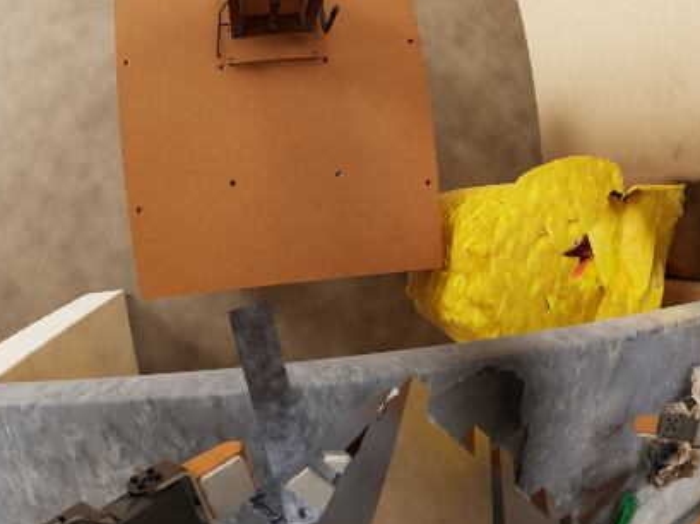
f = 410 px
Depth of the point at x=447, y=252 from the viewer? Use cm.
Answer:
That's 82.2 centimeters.
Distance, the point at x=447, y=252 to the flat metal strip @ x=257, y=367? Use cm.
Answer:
Just about 63.4 centimeters.
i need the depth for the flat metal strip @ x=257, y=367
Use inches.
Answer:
It's about 9.8 inches away.
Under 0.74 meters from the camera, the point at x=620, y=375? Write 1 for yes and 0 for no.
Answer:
1
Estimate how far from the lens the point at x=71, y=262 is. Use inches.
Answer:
About 35.8 inches.
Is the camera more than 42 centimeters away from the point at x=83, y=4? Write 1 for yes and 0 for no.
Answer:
1
